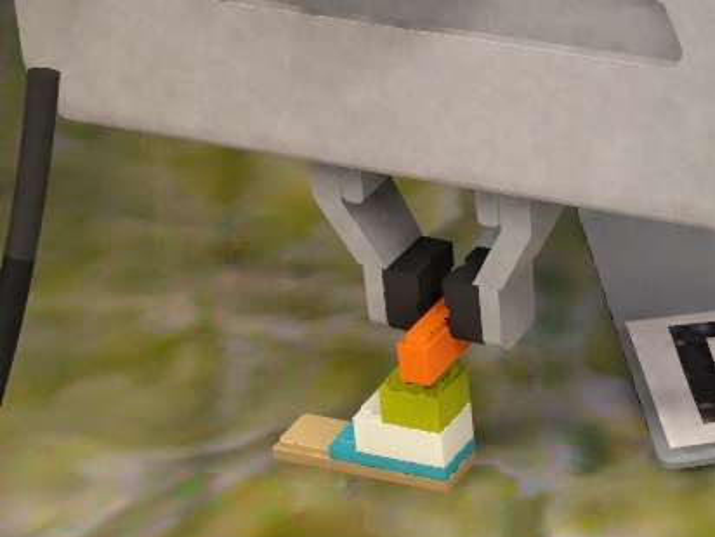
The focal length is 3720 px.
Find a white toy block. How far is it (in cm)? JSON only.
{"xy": [427, 444], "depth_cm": 88.1}
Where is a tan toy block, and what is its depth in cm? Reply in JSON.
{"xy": [318, 437], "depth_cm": 90.3}
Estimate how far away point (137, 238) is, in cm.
101.2
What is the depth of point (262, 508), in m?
0.886
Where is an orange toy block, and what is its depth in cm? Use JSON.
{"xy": [424, 343], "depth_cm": 85.8}
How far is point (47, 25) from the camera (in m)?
0.860
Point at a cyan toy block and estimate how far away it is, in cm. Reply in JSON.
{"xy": [344, 445], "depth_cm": 89.5}
